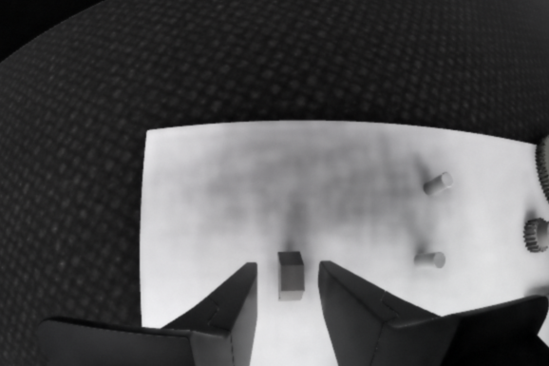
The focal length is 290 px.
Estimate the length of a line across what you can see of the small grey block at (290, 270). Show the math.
True size ≈ 2.1 cm
Edges: (290, 252), (291, 301)
Size in the image = √((291 − 290)² + (301 − 252)²) = 49 px
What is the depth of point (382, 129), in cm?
14.0
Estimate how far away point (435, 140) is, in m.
0.14
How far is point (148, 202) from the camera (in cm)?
13.9
